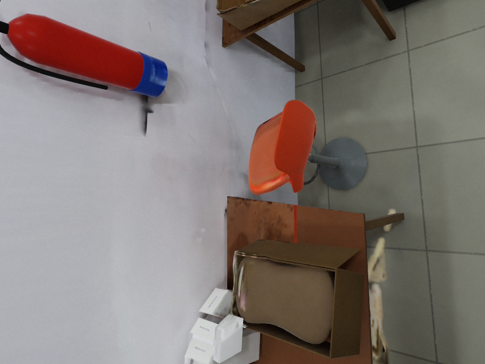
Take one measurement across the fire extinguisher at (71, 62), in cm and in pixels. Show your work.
Real size ≈ 17.9 cm
Endpoints: (64, 80), (85, 31)
Size in the image = √((85 - 64)² + (80 - 31)²) = 53 px
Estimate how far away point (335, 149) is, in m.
1.990
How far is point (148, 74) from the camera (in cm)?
112.1
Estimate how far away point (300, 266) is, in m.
1.056
